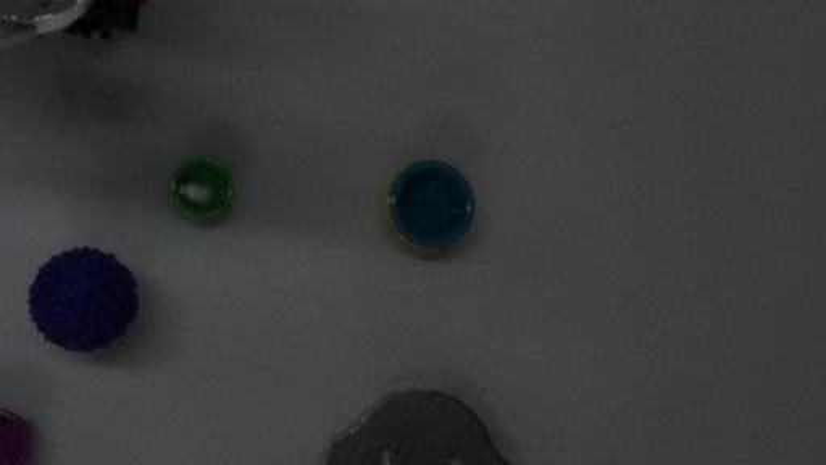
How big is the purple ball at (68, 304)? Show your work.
Physical size ≈ 8.3 cm
Opposite edges: (32, 318), (135, 281)
Size in the image = sqrt((135 - 32)^2 + (318 - 281)^2) = 109 px
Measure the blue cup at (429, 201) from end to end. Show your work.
Physical size ≈ 8.0 cm
Opposite edges: (411, 164), (451, 243)
Size in the image = sqrt((451 - 411)^2 + (243 - 164)^2) = 89 px
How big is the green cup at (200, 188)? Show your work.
Physical size ≈ 5.5 cm
Opposite edges: (169, 188), (233, 188)
Size in the image = 233 - 169 = 64 px
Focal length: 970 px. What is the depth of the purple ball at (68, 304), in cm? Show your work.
Distance = focal length * physical size / size in the image = 970 * 8.3 / 109 = 73.9 cm
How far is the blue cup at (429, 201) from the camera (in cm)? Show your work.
Distance = focal length * physical size / size in the image = 970 * 8.0 / 89 = 87.2 cm
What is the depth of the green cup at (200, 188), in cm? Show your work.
Distance = focal length * physical size / size in the image = 970 * 5.5 / 64 = 83.4 cm
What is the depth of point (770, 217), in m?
1.033
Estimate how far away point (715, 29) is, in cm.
103.3
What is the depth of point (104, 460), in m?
0.848
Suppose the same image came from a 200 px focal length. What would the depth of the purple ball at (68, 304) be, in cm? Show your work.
Distance = focal length * physical size / size in the image = 200 * 8.3 / 109 = 15.2 cm
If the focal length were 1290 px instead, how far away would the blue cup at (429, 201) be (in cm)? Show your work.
Distance = focal length * physical size / size in the image = 1290 * 8.0 / 89 = 116.0 cm
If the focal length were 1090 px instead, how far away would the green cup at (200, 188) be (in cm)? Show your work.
Distance = focal length * physical size / size in the image = 1090 * 5.5 / 64 = 93.7 cm
